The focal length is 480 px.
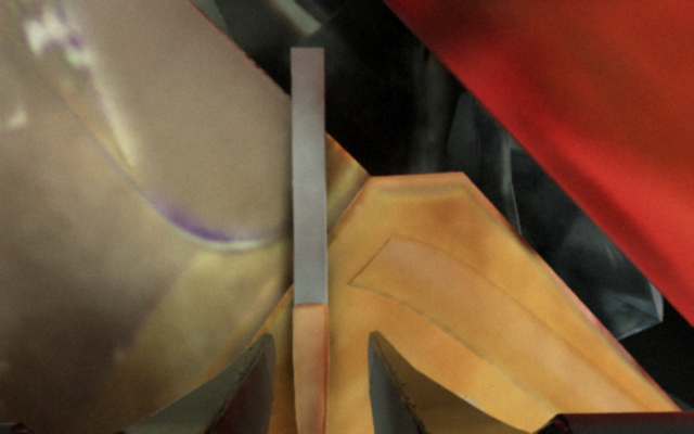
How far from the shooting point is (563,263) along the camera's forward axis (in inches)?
34.73

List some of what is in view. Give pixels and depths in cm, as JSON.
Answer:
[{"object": "silver file", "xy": [315, 333], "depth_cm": 16.1}]

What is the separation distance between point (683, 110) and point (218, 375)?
11.3 cm

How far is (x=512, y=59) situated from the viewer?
0.14 metres

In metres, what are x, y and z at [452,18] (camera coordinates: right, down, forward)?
(0.032, -0.060, 0.146)

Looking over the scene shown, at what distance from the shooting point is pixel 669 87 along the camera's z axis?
0.10 metres

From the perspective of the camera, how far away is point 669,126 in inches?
4.29

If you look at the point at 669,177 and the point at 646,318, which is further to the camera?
the point at 646,318

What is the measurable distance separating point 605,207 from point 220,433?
5.94 inches

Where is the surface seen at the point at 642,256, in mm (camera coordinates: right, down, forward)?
(112, 15, 183)

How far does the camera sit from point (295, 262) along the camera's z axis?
0.17 metres

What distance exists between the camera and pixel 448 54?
169 mm

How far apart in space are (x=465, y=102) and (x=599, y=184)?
1.983 ft

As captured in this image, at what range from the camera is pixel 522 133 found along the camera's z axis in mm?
176

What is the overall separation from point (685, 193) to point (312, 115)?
0.11 meters

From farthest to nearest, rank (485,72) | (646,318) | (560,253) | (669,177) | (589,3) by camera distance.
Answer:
1. (560,253)
2. (646,318)
3. (485,72)
4. (669,177)
5. (589,3)

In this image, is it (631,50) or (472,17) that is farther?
(472,17)

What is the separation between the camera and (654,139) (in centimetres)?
11.7
